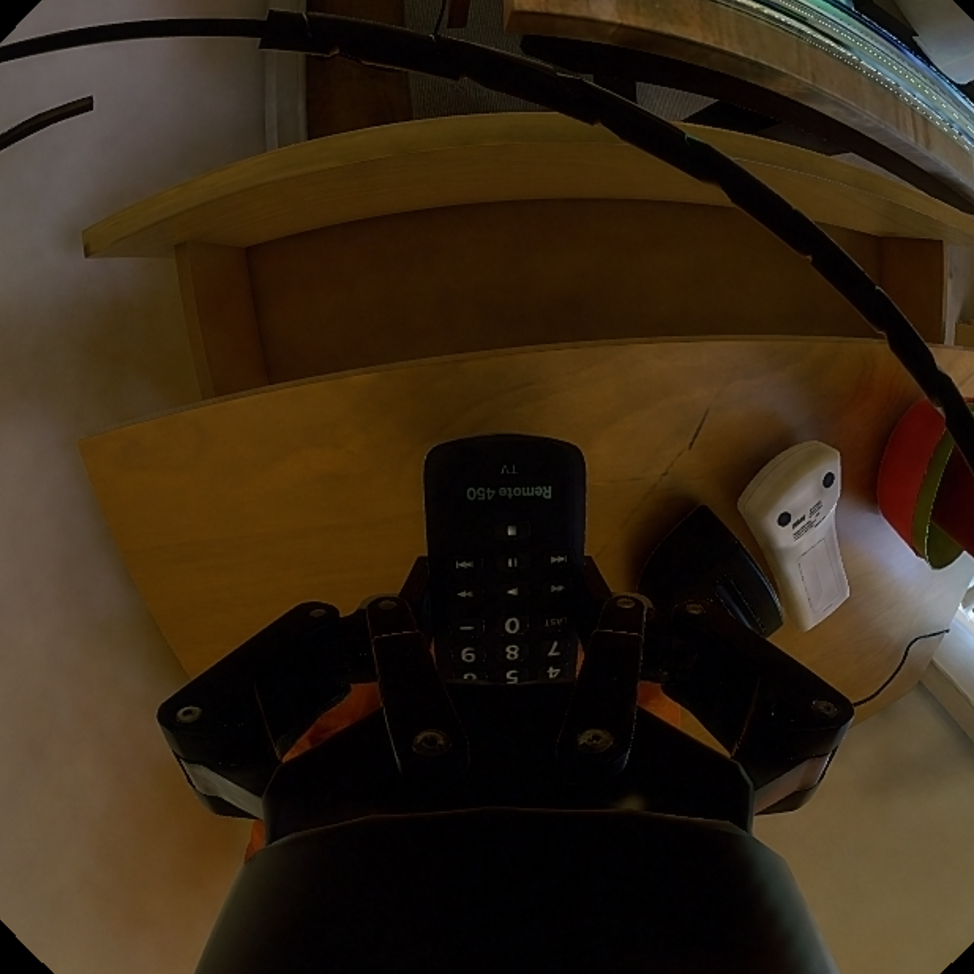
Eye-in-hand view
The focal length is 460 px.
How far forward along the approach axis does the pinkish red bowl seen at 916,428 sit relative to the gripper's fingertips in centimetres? 5.0 cm.
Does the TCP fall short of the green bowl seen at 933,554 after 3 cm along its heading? Yes.
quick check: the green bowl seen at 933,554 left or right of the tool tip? Right.
